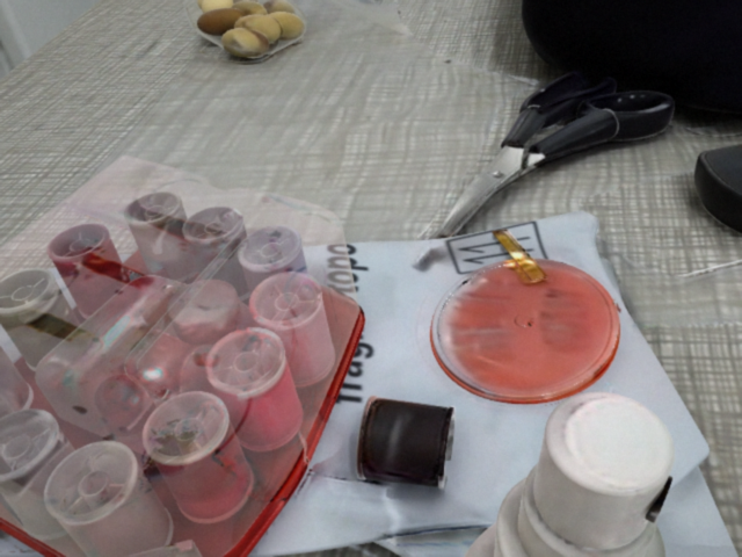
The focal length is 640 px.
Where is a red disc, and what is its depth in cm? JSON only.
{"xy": [477, 325], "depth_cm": 22.5}
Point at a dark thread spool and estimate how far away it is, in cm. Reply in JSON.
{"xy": [405, 440], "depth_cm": 17.2}
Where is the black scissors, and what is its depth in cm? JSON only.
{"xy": [618, 118], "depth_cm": 32.4}
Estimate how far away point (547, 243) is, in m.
0.253
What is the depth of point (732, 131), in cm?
32.9
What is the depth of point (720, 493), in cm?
18.5
